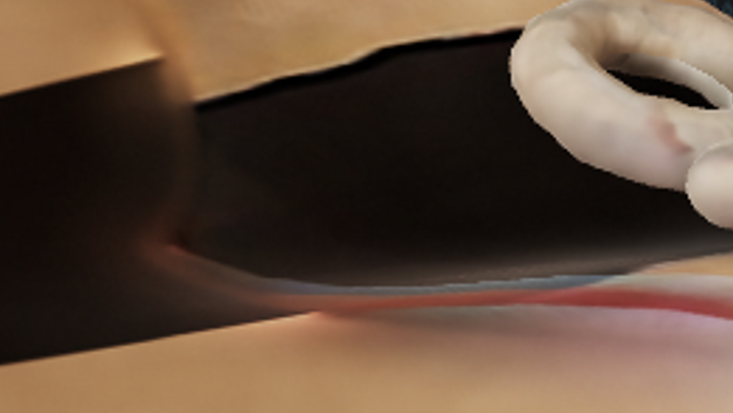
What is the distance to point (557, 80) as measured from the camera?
0.325m

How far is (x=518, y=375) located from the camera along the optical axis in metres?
0.263

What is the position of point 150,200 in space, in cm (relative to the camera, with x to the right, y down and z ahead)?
(-4.4, -0.1, 33.8)

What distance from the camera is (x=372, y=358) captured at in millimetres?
272

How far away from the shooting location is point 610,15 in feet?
1.152

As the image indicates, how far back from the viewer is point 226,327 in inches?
11.47

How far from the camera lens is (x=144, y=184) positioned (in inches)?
13.41

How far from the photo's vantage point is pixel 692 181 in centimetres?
30.9

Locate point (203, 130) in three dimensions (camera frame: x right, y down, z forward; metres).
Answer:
(-0.034, -0.016, 0.352)

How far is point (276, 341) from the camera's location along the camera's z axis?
28.2 centimetres

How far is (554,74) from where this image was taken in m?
0.326
